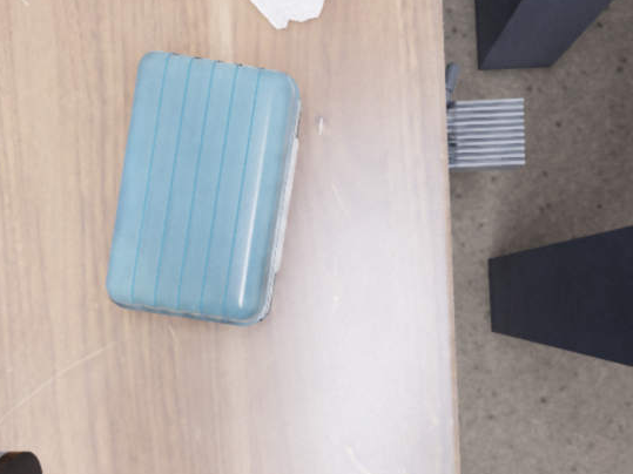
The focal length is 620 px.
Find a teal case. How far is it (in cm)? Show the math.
Location: (165, 237)
Edge pixels: (187, 317), (225, 62)
Apparent size = √((225 - 187)² + (317 - 62)²) = 258 px
Real size ≈ 11.3 cm
Distance = focal length · real size / apparent size = 620 · 11.3 / 258 = 27.2 cm
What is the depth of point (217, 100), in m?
0.272
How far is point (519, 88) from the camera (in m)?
1.196
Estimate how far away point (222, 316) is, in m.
0.279
